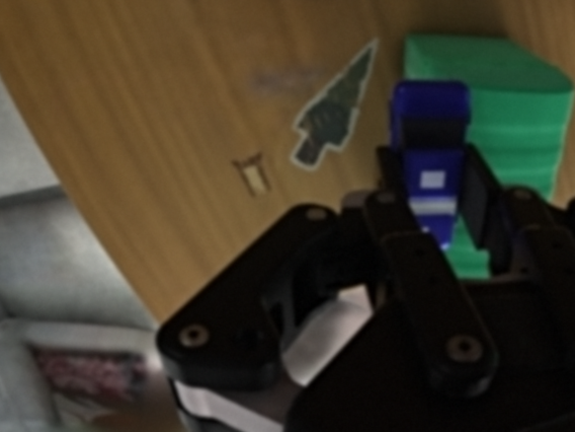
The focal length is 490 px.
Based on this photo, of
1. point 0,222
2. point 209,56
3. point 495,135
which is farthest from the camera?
point 0,222

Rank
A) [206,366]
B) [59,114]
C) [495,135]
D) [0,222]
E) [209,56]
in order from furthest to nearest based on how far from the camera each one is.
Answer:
[0,222] → [59,114] → [209,56] → [495,135] → [206,366]

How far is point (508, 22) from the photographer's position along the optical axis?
252mm

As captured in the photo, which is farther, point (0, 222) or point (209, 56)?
point (0, 222)

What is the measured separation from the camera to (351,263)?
0.124 m

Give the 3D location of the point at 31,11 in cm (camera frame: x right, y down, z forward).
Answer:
(-16.1, -12.1, 26.0)

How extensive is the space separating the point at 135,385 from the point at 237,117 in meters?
0.828

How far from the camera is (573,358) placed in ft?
0.237

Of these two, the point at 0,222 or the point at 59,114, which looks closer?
the point at 59,114

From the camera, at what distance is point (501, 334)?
83mm

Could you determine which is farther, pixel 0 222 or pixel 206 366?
pixel 0 222

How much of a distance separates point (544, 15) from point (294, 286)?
0.761ft

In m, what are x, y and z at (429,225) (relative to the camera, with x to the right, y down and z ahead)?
(0.050, 0.004, 0.170)

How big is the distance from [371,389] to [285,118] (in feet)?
0.762

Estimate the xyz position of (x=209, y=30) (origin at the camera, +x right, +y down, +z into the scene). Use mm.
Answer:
(-46, -104, 265)

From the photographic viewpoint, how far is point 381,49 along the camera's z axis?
0.874 ft

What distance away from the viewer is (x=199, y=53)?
27.3 centimetres

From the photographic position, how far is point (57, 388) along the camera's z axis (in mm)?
940

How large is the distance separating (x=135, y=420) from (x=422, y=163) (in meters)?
1.053

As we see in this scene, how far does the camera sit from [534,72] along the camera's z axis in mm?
197

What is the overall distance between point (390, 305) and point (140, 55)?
9.33 inches

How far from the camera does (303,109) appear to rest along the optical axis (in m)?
0.289

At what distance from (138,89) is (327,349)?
0.814 metres
